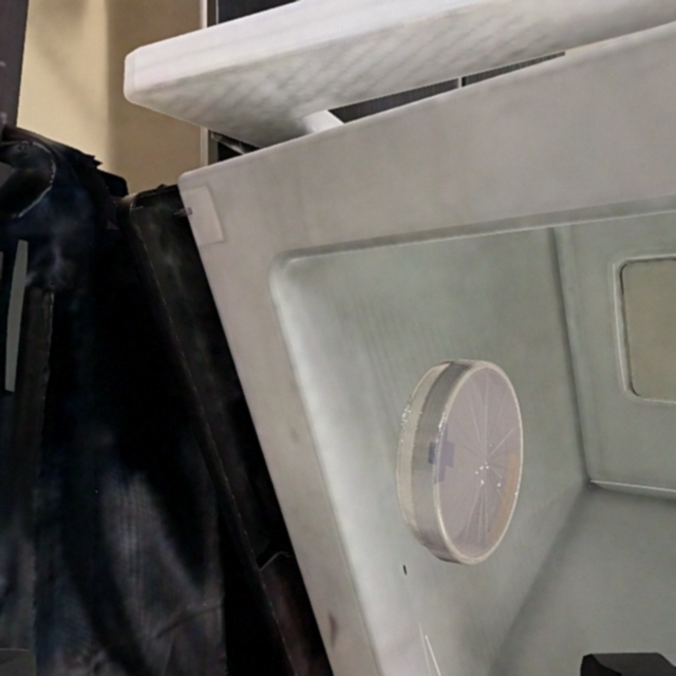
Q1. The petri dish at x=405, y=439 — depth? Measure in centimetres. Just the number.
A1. 24.6

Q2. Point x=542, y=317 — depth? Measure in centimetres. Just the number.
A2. 38.5

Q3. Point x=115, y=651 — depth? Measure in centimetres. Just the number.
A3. 23.2

